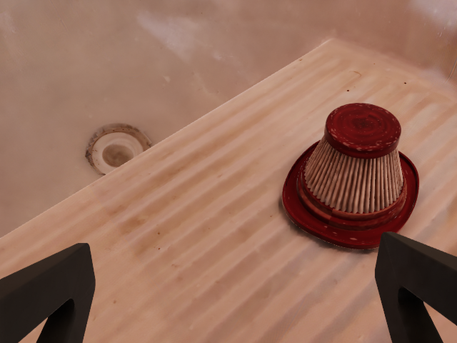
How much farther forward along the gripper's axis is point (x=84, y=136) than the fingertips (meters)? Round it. About 0.39 m along the axis.
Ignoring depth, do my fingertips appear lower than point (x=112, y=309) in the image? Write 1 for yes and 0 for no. 0.
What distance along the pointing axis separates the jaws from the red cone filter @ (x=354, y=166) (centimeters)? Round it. The red cone filter @ (x=354, y=166) is 15 cm ahead.
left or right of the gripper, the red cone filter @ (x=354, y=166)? Right, I think.
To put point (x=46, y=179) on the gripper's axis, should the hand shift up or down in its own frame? For pointing at point (x=46, y=179), the required vertical shift in the gripper's own frame is down.
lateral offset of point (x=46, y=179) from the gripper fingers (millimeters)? Roughly 205 mm to the left for point (x=46, y=179).
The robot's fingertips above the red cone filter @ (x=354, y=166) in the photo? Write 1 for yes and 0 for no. 0.
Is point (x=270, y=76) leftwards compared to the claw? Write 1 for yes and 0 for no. 0
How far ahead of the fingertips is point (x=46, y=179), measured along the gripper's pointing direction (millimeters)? Roughly 331 mm ahead of the tips.
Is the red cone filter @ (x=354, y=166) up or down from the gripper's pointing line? For pointing at the red cone filter @ (x=354, y=166), the required vertical shift in the gripper's own frame is down.
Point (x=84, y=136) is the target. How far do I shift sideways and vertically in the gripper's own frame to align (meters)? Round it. The in-plane displacement from the gripper axis to point (x=84, y=136) amounts to 0.18 m to the left and 0.11 m down.
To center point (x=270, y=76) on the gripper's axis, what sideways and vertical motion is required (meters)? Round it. The sideways and vertical offset from the gripper's axis to point (x=270, y=76) is 0.04 m to the right and 0.03 m down.
